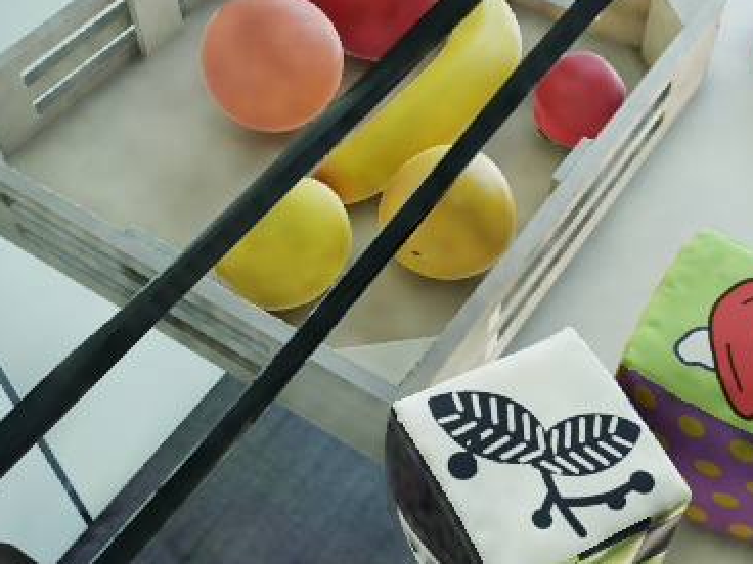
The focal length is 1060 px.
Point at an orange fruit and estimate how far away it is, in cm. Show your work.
Position in the image: (244, 66)
Edges: (201, 60), (343, 60)
Size in the image = 343 − 201 = 142 px
Real size ≈ 7.0 cm
Depth = focal length × real size ÷ size in the image = 1060 × 7.0 ÷ 142 = 52.3 cm
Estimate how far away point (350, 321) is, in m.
0.486
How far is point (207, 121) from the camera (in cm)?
56.7
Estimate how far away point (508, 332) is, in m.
0.474
